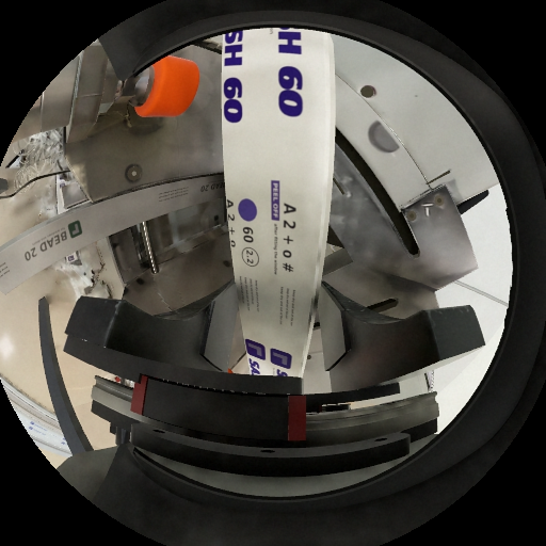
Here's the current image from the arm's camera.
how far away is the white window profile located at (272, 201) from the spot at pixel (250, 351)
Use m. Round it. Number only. 0.14
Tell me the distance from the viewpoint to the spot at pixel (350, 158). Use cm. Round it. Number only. 15
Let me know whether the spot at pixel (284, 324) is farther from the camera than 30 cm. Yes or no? No
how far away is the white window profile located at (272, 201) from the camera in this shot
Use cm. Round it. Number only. 10
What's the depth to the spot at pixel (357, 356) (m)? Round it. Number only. 0.07
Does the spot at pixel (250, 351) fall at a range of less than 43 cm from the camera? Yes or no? Yes
